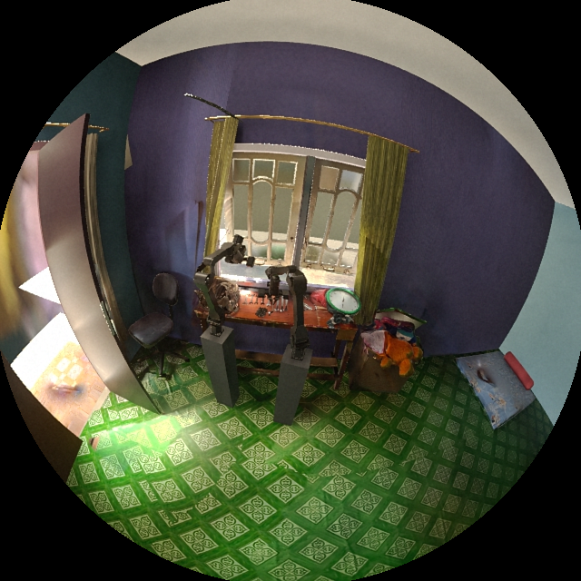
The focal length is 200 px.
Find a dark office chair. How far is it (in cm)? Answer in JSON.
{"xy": [161, 324], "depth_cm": 144.8}
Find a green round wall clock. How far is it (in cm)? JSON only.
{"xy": [335, 296], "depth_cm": 147.7}
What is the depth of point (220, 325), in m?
1.004
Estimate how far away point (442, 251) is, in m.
1.413
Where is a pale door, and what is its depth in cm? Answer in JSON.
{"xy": [91, 332], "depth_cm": 76.1}
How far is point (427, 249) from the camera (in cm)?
140.9
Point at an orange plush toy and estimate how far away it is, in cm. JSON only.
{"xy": [403, 349], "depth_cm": 131.7}
